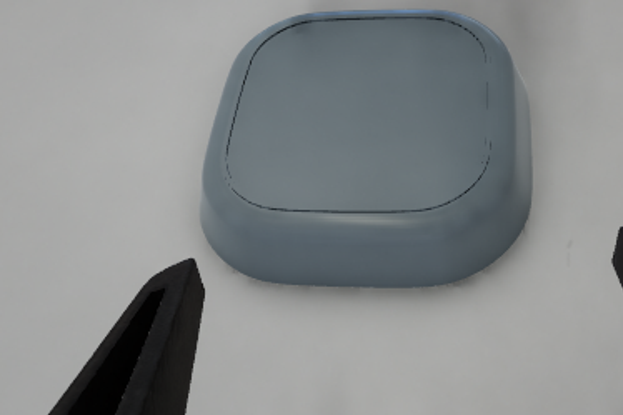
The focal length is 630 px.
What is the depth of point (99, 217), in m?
0.25
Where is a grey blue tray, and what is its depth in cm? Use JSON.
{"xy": [330, 169], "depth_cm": 22.3}
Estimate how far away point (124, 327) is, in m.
0.10
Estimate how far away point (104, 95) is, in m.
0.29
